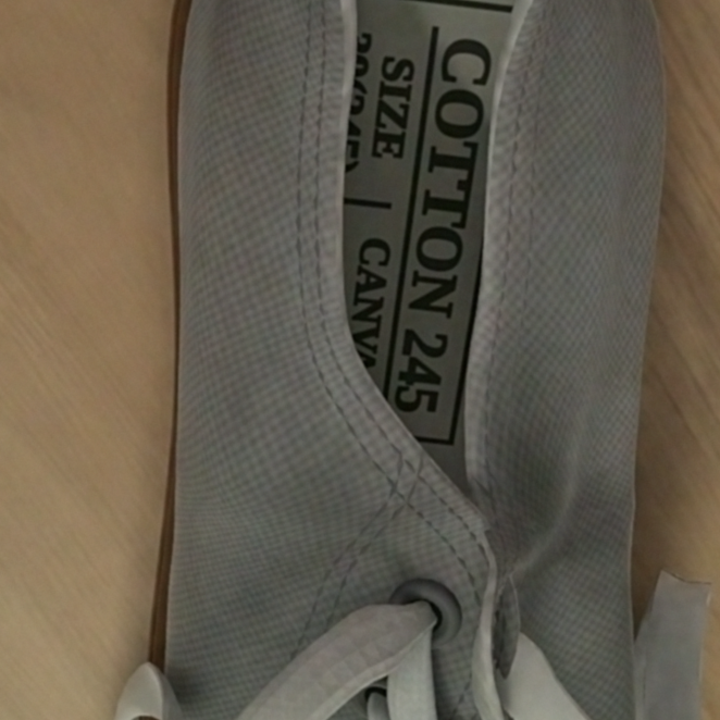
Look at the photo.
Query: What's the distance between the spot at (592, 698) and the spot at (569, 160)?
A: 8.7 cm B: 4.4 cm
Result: A
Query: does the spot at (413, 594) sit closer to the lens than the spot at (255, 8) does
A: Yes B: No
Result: B
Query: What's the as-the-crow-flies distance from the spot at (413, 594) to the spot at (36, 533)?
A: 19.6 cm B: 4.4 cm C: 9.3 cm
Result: C
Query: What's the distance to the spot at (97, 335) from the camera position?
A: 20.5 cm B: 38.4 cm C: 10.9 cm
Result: A
